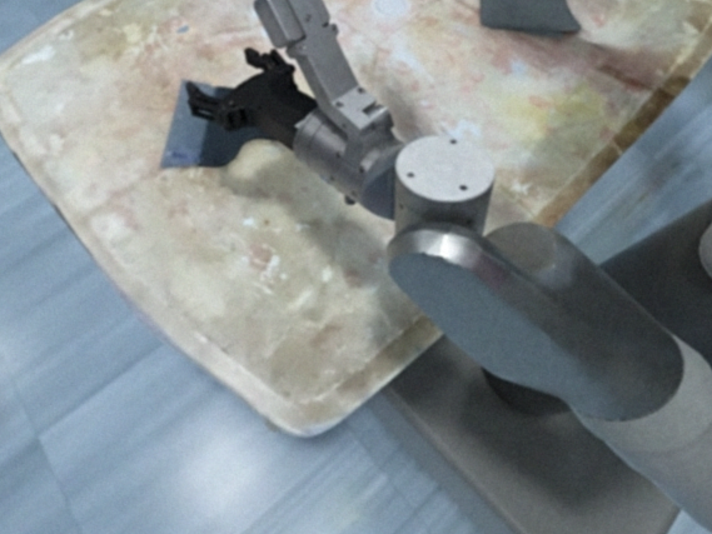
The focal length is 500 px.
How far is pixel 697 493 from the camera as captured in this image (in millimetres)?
483

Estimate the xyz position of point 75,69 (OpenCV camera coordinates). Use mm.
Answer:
(-451, -316, 681)

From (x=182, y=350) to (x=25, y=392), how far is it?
2.811 feet

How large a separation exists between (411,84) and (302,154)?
1.464 feet

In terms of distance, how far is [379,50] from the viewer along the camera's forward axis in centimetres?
80.0

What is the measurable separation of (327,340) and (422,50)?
49.0cm

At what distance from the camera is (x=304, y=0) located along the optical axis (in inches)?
12.73

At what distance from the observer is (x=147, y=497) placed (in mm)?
1172

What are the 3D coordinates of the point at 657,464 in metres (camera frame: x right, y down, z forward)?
(0.188, 0.119, 0.464)

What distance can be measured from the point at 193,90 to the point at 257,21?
41.3 centimetres

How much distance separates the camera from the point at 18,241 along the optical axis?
125.9 centimetres

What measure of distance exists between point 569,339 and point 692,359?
0.133m

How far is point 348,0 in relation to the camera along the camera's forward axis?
2.721 feet

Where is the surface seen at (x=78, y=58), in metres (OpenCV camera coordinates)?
(-0.454, -0.340, 0.688)

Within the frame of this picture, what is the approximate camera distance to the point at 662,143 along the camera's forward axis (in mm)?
1779

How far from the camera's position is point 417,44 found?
817 millimetres

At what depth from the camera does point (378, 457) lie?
1.313 m

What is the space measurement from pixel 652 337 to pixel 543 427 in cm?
76.4
